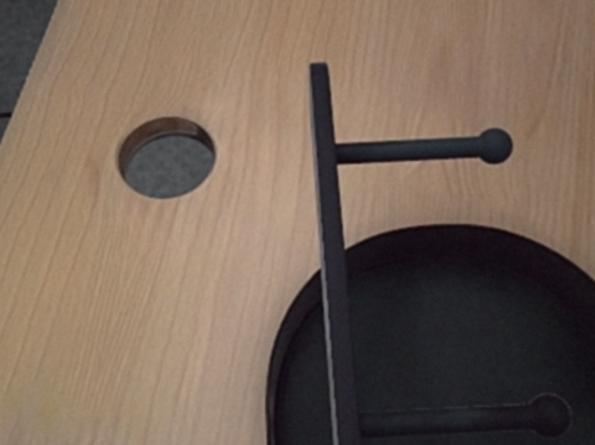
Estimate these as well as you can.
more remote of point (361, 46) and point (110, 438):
point (361, 46)
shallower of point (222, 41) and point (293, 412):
point (293, 412)
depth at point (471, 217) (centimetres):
39.0
